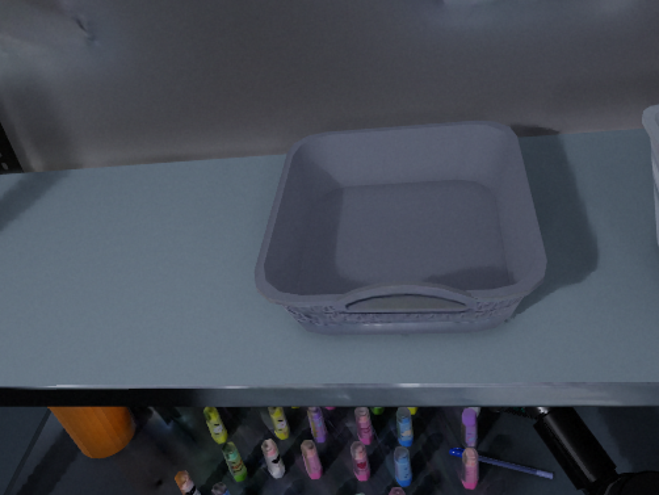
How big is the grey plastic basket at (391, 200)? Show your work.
Real span ≈ 24.9 cm
Edge pixels: (265, 231), (538, 225)
Span in the image = sqrt((538 - 265)^2 + (231 - 225)^2) = 273 px
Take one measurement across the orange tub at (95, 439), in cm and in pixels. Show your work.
Real span ≈ 9.9 cm
Edge pixels: (66, 432), (133, 432)
Span in the image = 133 - 66 = 67 px
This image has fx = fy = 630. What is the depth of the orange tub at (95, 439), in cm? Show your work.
Depth = focal length * real span / span in the image = 630 * 9.9 / 67 = 93.1 cm
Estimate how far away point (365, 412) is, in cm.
87.3
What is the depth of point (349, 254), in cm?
65.1
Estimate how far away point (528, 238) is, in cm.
54.7
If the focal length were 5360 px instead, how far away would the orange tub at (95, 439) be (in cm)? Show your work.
Depth = focal length * real span / span in the image = 5360 * 9.9 / 67 = 792.0 cm
